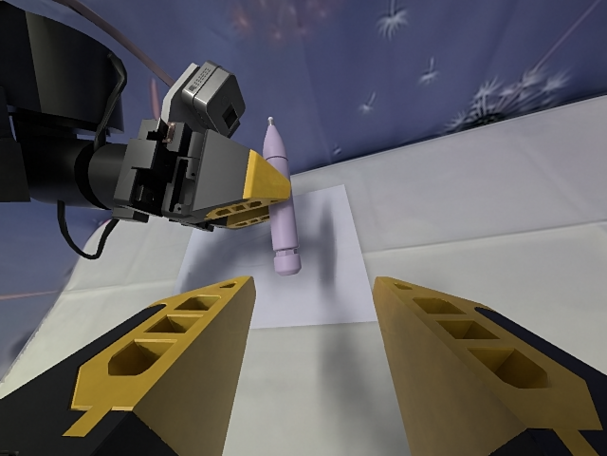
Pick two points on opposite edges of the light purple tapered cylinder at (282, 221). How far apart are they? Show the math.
True size ≈ 2.1 cm
Endpoints: (270, 223), (295, 220)
Size in pixels = √((295 - 270)² + (223 - 220)²) = 25 px
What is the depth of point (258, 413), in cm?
19.5
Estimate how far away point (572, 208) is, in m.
0.212
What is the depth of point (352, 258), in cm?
25.0
